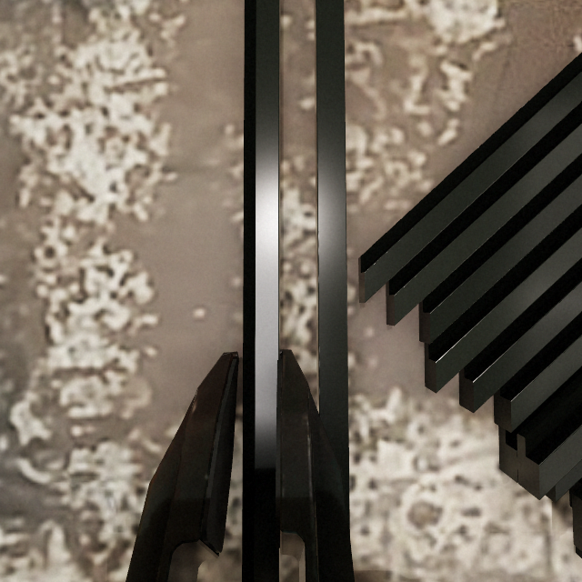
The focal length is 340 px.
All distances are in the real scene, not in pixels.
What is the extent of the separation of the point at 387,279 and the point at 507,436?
2.82 inches

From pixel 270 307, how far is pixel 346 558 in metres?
0.066

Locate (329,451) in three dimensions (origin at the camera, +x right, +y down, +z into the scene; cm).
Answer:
(1.0, 4.0, 8.5)

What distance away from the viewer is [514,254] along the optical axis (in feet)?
0.389

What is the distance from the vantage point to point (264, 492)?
107 mm

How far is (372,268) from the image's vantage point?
118 millimetres

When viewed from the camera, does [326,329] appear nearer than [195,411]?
No

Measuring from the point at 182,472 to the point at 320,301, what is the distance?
64mm

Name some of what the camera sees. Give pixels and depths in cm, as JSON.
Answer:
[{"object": "dark moulding strip", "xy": [265, 265], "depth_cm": 11.0}]

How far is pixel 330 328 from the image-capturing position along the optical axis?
115 mm

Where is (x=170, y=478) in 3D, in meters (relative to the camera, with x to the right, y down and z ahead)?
(-0.029, 0.045, 0.081)

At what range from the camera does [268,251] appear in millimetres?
110

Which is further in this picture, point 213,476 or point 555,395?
point 555,395

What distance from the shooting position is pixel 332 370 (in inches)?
4.49

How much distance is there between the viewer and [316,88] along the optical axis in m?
0.118

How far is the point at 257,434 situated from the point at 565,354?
0.108 meters

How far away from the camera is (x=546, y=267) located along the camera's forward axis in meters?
0.118
